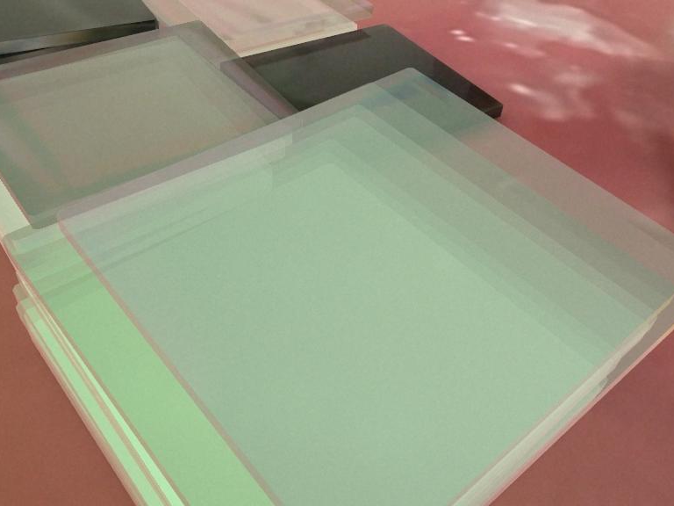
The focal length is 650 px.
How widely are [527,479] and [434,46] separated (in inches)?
5.34

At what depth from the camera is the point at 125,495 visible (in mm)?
91

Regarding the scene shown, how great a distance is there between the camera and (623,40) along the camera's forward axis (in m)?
0.205

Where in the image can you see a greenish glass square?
(62, 292)

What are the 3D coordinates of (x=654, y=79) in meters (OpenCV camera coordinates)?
(0.093, -0.051, 0.188)

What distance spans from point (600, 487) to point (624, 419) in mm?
14

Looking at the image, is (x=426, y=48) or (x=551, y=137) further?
(x=426, y=48)

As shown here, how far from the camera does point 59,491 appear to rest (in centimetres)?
9.0

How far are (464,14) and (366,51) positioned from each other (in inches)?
1.97

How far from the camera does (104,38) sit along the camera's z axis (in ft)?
0.503

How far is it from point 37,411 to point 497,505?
6.9 cm

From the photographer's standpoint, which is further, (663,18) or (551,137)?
(663,18)

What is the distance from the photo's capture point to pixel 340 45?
18.1cm

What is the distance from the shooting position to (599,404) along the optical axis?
0.347 ft

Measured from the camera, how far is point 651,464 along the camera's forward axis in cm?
9.8

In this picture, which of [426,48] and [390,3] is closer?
[426,48]

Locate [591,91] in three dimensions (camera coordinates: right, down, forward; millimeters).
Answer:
(71, -45, 180)

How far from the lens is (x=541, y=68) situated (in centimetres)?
18.7
